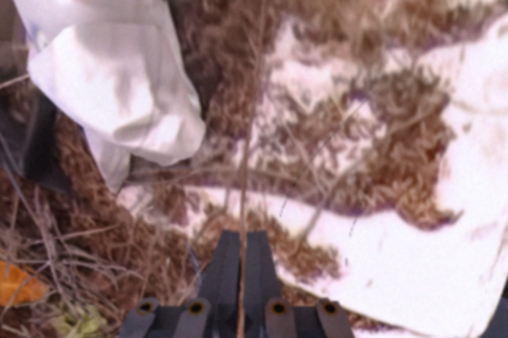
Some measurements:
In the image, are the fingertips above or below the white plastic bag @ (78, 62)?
Below.
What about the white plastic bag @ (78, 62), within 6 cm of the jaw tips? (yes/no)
No.
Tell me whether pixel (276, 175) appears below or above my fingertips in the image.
Above.
